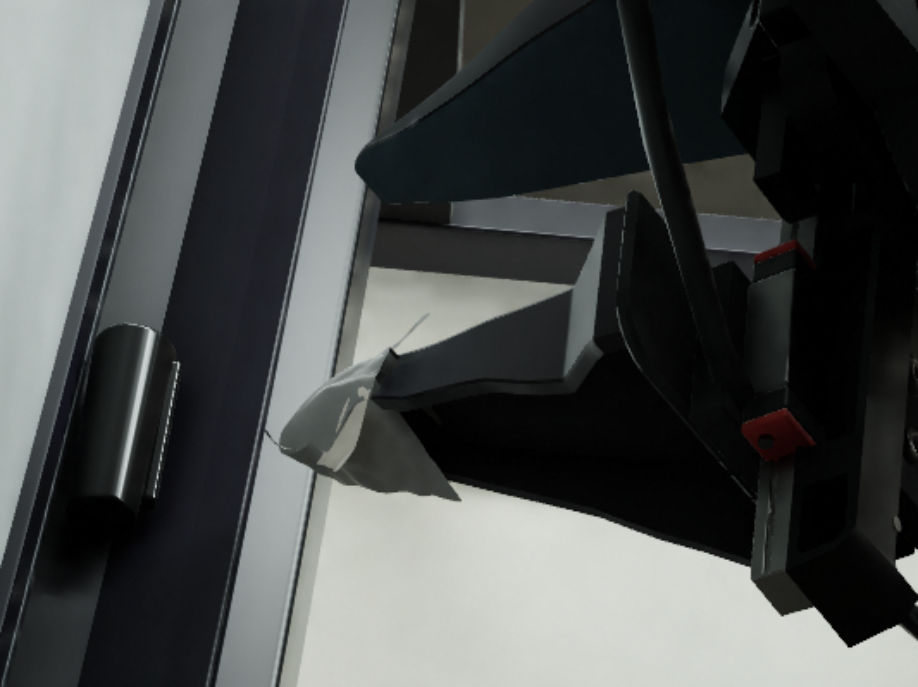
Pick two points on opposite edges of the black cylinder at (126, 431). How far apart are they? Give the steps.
Actual size ~ 1.5 cm
Opposite edges: (81, 424), (168, 439)
Apparent size = sqrt((168 - 81)**2 + (439 - 424)**2) = 88 px
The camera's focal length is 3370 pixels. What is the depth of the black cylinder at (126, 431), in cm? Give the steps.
Depth = focal length * actual size / apparent size = 3370 * 1.5 / 88 = 57.4 cm
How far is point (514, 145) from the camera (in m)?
0.538
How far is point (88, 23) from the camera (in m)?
0.567
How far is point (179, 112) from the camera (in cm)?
63.2
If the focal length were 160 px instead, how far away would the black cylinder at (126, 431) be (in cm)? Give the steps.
Depth = focal length * actual size / apparent size = 160 * 1.5 / 88 = 2.7 cm
